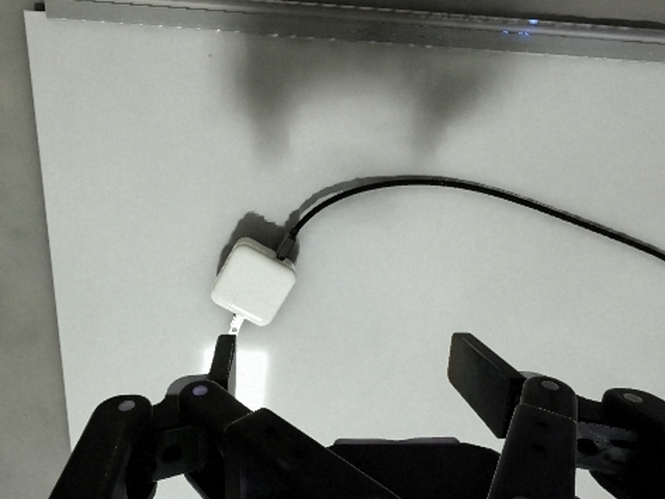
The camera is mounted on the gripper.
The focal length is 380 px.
[request] how far between the black charging cable near (464, 184) and the white charger near (253, 286)
Use a full sentence.
[reply] From the black charging cable near (464, 184) to the white charger near (253, 286) it is 15.4 cm.
[request] how far between the surface at (2, 0) and the surface at (72, 287)
Use a full sentence.
[reply] From the surface at (2, 0) to the surface at (72, 287) it is 18.1 cm.
[request] how far between the surface at (260, 425) and the surface at (6, 180)
Use a full sentence.
[reply] From the surface at (260, 425) to the surface at (6, 180) it is 26.2 cm.
[request] how far between the surface at (187, 51) and the surface at (48, 255)
Use a full sentence.
[reply] From the surface at (187, 51) to the surface at (48, 255) it is 16.8 cm.
[request] The white charger near (253, 286) or the black charging cable near (464, 184): which one is farther away from the camera? Use a full sentence.
[reply] When the white charger near (253, 286) and the black charging cable near (464, 184) are compared by camera distance, the farther is the black charging cable.
